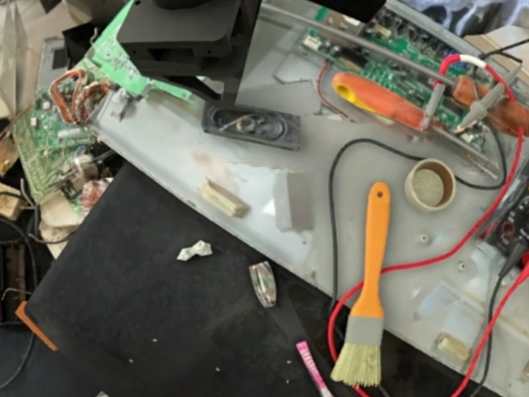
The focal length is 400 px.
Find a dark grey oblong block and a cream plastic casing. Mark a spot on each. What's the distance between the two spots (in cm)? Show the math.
Dark grey oblong block: at (270, 132), depth ≈ 34.4 cm
Cream plastic casing: at (0, 67), depth ≈ 92.1 cm
Difference across the image ≈ 64.3 cm
Depth difference = 92.1 - 34.4 = 57.7 cm
Total distance = sqrt(difference across the image^2 + depth difference^2) = sqrt(64.3^2 + 57.7^2) = 86.4 cm
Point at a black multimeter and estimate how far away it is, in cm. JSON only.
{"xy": [510, 224], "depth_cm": 28.3}
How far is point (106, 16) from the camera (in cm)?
84.0
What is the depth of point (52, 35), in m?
0.990
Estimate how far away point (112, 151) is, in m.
0.635
